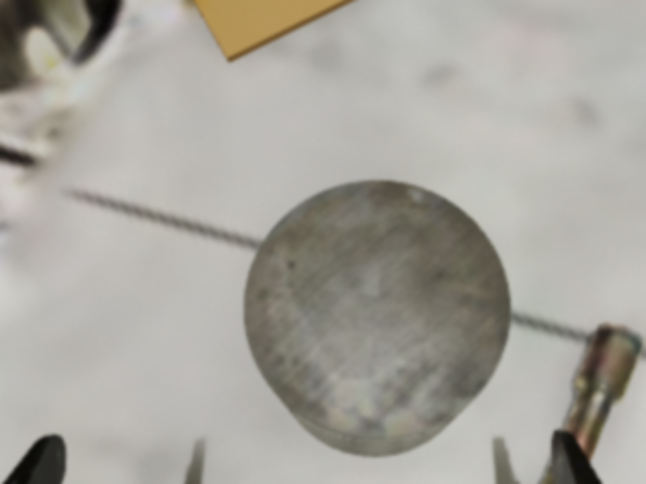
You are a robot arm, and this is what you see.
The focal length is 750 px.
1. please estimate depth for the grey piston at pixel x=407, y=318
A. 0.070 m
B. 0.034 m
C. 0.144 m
C
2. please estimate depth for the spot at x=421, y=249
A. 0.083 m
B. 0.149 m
B
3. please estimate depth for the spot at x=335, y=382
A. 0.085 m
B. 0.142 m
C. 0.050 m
B
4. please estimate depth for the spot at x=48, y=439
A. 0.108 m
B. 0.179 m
A
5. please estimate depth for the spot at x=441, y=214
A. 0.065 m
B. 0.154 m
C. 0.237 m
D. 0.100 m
B
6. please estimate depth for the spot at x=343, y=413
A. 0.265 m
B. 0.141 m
B
